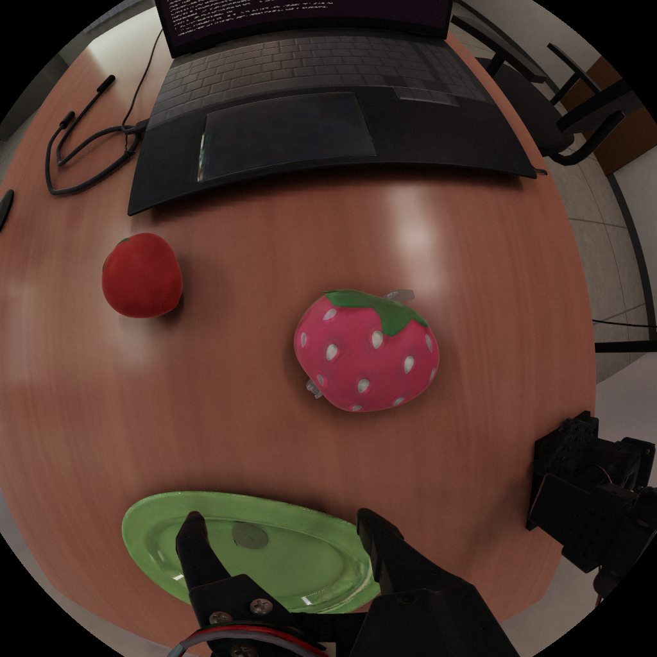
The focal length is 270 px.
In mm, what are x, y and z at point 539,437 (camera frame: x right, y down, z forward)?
(176, 90, 159)

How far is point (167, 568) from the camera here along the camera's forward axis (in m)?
0.135

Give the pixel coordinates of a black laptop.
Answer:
(262, 87)

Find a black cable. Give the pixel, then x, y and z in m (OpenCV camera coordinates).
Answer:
(71, 190), at (-0.268, -0.144, 0.157)

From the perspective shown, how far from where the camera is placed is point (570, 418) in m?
0.157

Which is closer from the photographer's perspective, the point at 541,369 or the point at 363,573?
the point at 363,573

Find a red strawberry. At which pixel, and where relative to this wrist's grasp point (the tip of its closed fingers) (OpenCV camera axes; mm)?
[156, 278], offset (-92, -116, 15)

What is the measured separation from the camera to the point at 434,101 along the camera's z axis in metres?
0.157

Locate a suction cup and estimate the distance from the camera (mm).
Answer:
[241, 530], 143 mm

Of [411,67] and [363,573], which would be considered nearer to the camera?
[363,573]

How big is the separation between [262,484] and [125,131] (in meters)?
0.331

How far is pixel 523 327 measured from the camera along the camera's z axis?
165 millimetres

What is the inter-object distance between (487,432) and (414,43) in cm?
40.2

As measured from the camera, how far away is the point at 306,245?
16.4cm

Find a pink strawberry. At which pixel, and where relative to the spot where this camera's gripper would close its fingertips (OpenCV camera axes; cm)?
[391,358], offset (2.9, -7.6, 1.0)

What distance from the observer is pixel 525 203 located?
173 mm

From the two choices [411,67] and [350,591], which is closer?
[350,591]

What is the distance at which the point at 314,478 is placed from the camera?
15.4 cm

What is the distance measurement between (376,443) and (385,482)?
1.22 inches

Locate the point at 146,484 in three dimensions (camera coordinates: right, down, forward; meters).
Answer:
(-0.142, 0.122, 0.149)

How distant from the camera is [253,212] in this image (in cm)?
16.5

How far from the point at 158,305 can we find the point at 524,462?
0.938 ft
